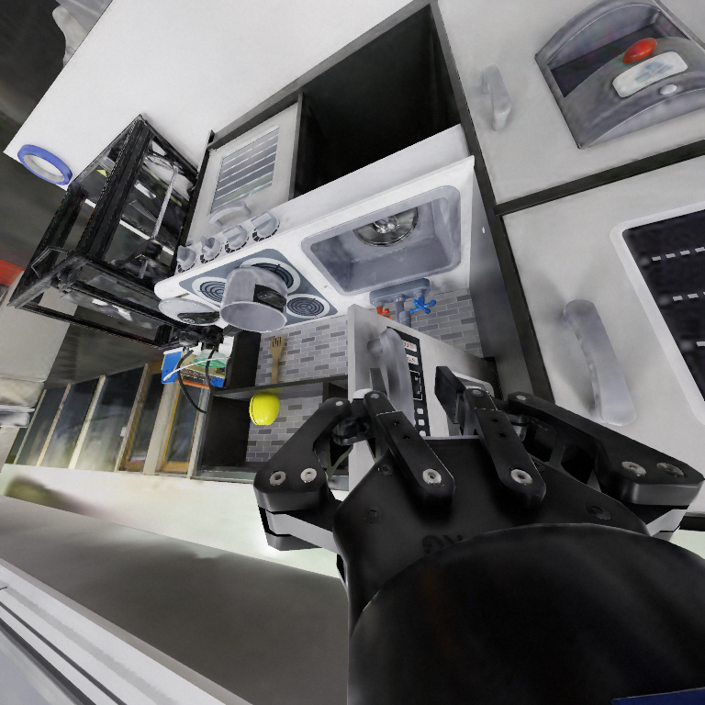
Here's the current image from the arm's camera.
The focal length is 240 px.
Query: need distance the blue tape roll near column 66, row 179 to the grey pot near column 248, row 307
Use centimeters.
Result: ~86.9 cm
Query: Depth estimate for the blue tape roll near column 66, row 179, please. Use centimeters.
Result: 78.9 cm or so.
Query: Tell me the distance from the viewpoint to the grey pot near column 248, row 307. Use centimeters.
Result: That's 53.9 cm.
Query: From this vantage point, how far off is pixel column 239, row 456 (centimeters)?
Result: Roughly 61.6 cm.
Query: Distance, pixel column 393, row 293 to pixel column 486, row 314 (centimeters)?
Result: That's roughly 19.8 cm.
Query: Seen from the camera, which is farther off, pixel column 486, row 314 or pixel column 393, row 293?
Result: Pixel column 393, row 293, by depth.
